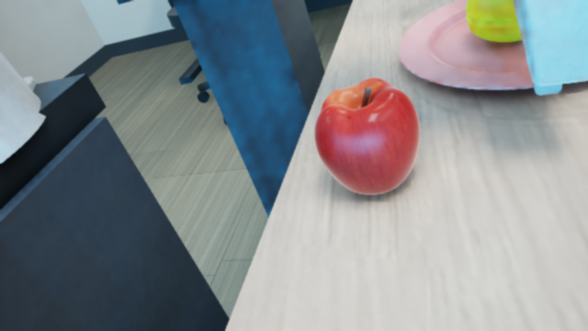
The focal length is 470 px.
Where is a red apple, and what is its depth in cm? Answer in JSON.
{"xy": [387, 121], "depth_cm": 30.1}
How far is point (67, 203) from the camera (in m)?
0.278
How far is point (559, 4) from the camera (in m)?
0.251
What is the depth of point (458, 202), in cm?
31.6
